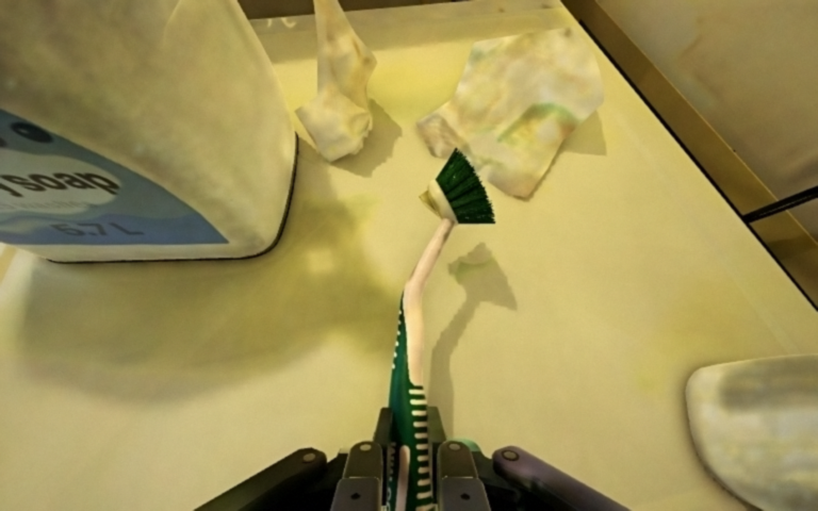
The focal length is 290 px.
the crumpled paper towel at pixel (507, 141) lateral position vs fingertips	4.0 in to the right
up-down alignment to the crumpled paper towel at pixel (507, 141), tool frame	8.6 in up
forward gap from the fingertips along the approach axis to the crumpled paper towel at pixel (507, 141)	4.9 in
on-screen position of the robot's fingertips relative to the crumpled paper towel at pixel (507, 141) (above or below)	below
